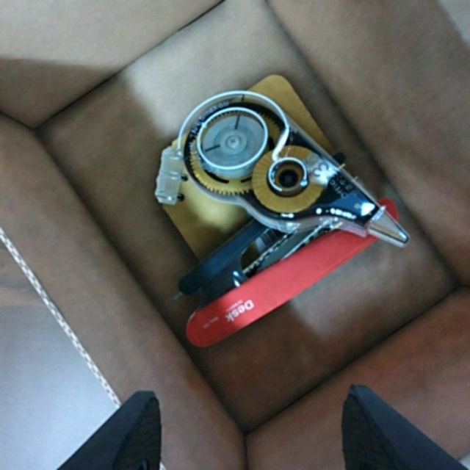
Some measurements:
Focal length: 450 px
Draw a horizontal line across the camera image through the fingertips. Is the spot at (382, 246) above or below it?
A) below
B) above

B)

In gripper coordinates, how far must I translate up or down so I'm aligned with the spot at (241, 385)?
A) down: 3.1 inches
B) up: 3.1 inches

A)

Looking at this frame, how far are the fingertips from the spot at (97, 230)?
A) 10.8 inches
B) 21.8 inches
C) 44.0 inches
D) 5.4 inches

D)

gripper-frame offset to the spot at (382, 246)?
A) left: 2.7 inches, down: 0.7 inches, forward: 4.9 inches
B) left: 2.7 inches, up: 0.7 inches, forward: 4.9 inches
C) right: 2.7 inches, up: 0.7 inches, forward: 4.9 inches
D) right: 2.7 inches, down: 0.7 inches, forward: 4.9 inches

D)

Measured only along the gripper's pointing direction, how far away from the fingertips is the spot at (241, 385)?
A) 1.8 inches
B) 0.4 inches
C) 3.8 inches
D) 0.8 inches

C)

